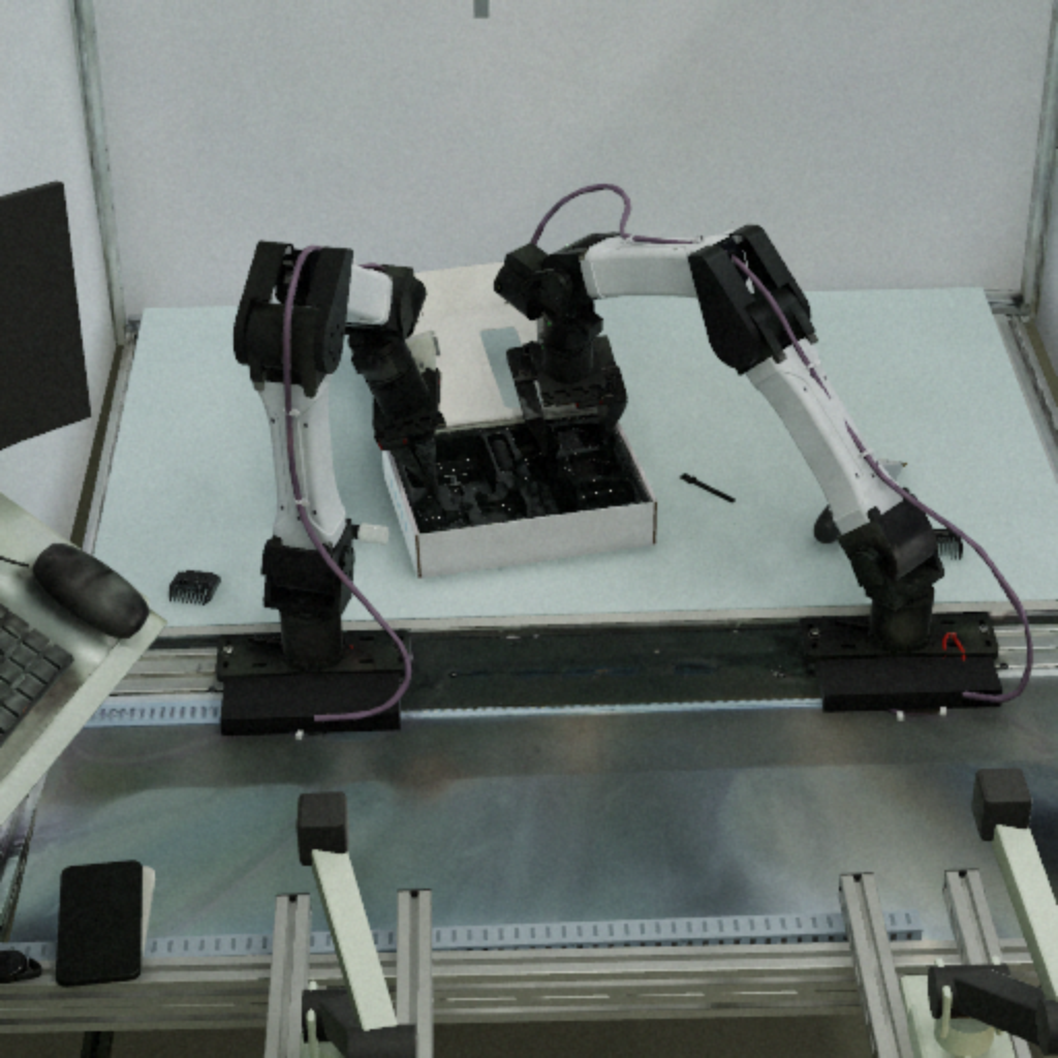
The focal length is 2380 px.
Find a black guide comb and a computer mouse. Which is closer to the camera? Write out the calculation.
Black guide comb: pixel (199, 581), depth ≈ 260.0 cm
Computer mouse: pixel (85, 581), depth ≈ 196.9 cm
Comparison: 196.9 < 260.0
Closer: computer mouse
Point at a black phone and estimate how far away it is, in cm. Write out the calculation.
Position in the image: (106, 906)
Endpoints: (57, 923), (142, 923)
Apparent size = 142 - 57 = 85 px
Real size ≈ 7.5 cm
Depth = focal length × real size / apparent size = 2380 × 7.5 / 85 = 210.0 cm
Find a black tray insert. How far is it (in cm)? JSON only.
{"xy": [486, 490], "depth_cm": 272.3}
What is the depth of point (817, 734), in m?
2.39
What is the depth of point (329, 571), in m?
2.39
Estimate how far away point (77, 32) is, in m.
2.88
